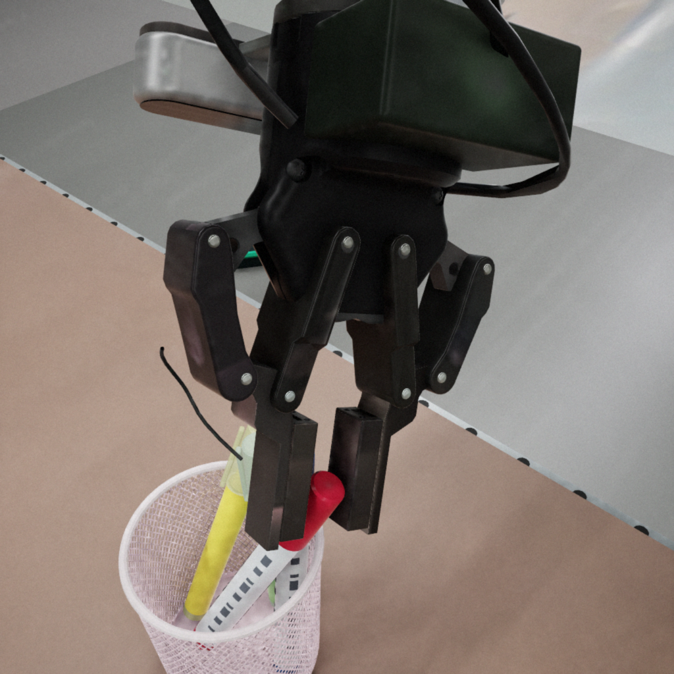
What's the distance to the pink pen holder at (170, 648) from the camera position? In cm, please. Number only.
29.8
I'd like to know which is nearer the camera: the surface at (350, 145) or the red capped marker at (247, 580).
surface at (350, 145)
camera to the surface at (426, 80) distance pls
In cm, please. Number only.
20.0
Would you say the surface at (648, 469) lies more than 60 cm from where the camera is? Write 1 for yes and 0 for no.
1
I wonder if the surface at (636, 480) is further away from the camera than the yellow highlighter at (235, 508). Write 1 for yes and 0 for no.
1
